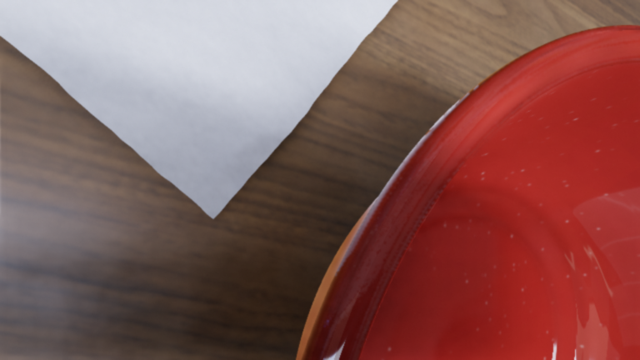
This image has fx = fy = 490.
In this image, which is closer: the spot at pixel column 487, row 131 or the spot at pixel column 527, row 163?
The spot at pixel column 487, row 131.
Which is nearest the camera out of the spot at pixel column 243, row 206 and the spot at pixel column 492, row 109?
The spot at pixel column 492, row 109.
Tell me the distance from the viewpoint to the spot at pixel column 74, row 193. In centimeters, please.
Approximately 16.8 cm.
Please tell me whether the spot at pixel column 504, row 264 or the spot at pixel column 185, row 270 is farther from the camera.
The spot at pixel column 185, row 270.
